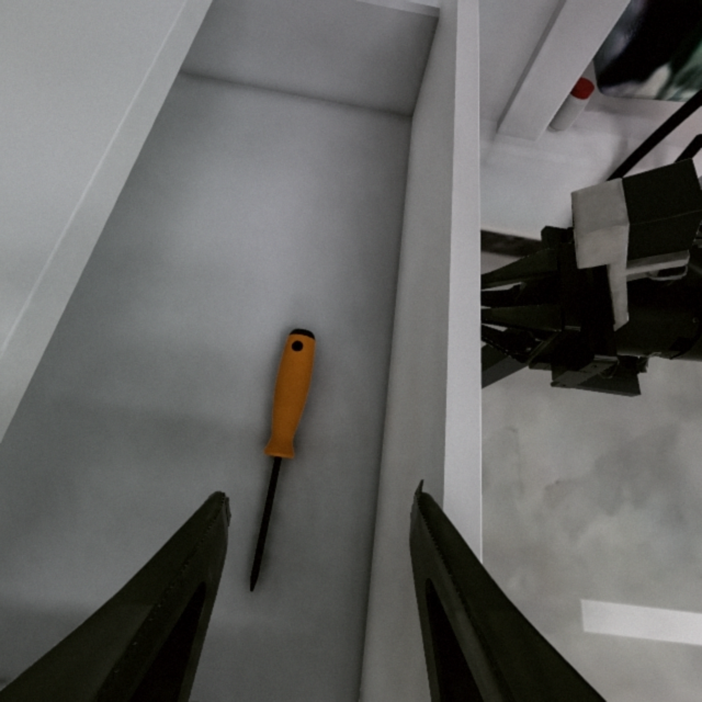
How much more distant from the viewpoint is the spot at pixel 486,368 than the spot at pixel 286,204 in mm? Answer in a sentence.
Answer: The distance from the camera to the spot at pixel 486,368 minus the distance to the spot at pixel 286,204 comes out to 294 millimetres.
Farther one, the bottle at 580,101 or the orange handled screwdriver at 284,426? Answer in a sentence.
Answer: Out of the bottle at 580,101 and the orange handled screwdriver at 284,426, the one further from the camera is the bottle.
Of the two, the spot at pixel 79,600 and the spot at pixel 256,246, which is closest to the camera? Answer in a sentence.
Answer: The spot at pixel 79,600 and the spot at pixel 256,246 differ in depth, and the closer of them is the spot at pixel 79,600.
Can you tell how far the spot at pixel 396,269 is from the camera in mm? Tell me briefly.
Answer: The spot at pixel 396,269 sits 315 millimetres from the camera.
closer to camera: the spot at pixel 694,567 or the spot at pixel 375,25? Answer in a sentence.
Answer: For the spot at pixel 694,567 versus the spot at pixel 375,25, closer to the camera is the spot at pixel 375,25.
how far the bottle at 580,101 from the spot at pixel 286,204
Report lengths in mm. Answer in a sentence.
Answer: Between the bottle at 580,101 and the spot at pixel 286,204, the distance is 727 millimetres.
